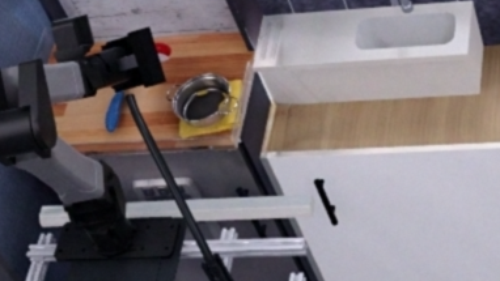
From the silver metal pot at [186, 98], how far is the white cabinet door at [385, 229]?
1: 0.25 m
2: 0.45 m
2: 0.45 m
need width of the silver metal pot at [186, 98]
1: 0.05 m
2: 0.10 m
2: 0.10 m
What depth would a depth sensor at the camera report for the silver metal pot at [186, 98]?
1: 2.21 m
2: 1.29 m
1: 2.21 m
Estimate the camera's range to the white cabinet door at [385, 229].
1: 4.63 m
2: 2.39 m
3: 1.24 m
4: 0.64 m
2: 2.39 m
